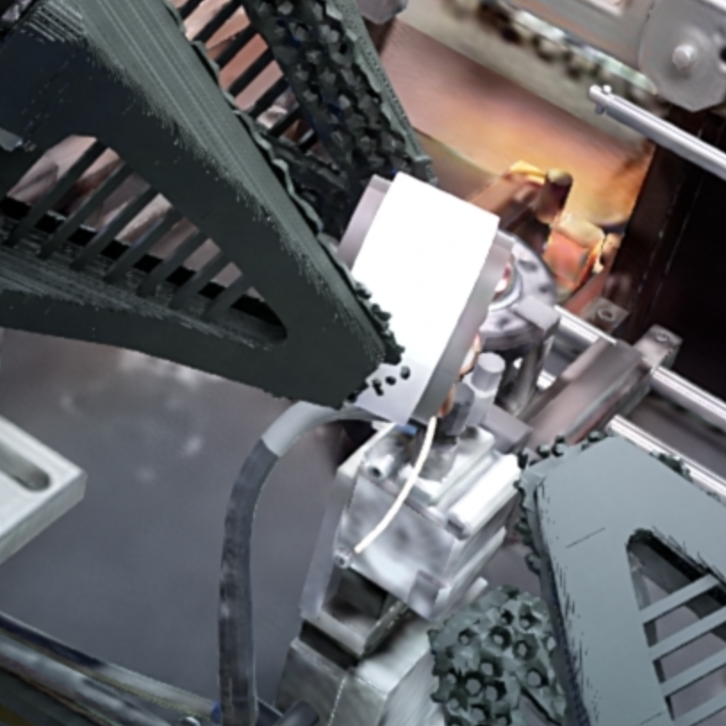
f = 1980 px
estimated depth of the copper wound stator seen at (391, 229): 29.3 centimetres
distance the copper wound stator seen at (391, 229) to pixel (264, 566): 36.7 centimetres
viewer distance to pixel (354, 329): 28.6 centimetres
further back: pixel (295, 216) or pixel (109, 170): pixel (109, 170)
